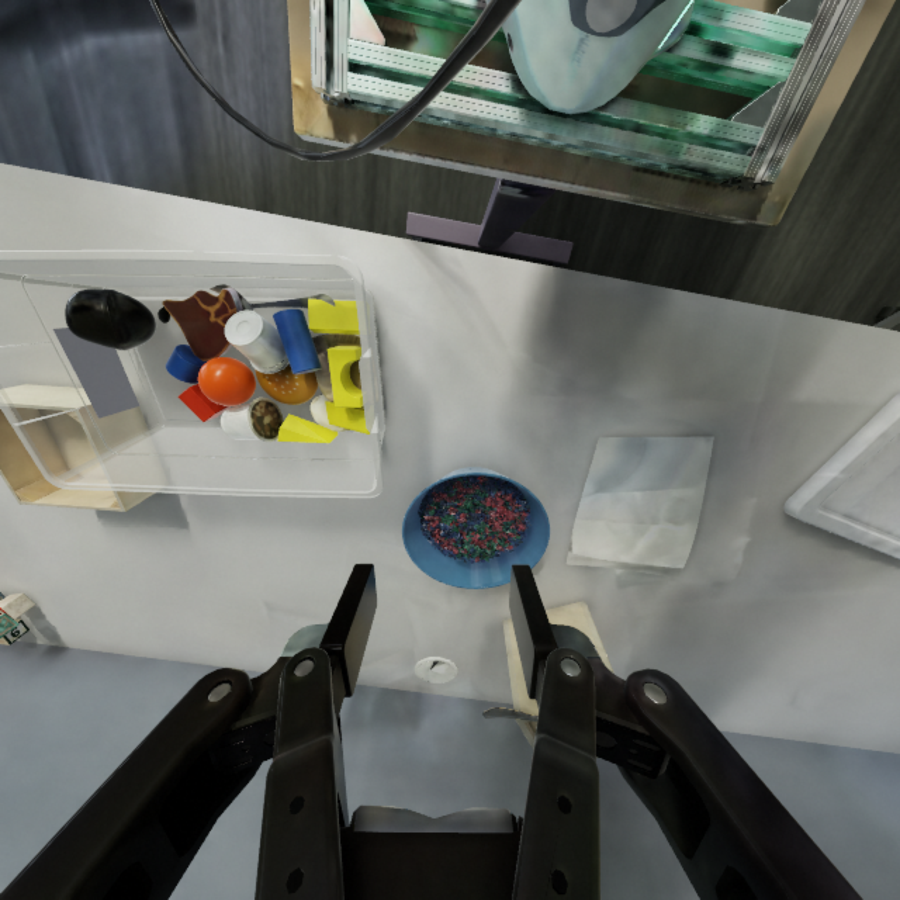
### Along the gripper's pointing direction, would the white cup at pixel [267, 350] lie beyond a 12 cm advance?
yes

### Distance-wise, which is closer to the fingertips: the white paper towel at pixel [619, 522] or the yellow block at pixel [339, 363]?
yellow block

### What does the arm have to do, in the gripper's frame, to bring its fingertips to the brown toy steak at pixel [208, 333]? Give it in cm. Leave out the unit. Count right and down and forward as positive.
(-24.3, -10.0, 23.7)

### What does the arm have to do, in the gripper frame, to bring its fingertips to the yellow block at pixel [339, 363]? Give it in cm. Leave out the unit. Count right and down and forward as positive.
(-10.7, -7.2, 22.0)

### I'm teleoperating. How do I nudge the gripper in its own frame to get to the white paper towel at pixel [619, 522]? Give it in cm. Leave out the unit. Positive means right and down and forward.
(23.9, 14.5, 27.8)

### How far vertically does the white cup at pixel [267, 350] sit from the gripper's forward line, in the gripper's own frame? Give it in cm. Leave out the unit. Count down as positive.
-8.5

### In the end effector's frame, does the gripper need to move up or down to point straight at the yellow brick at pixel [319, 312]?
up

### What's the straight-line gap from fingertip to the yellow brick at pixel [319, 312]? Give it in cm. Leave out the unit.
28.9

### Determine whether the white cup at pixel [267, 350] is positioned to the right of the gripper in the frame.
no

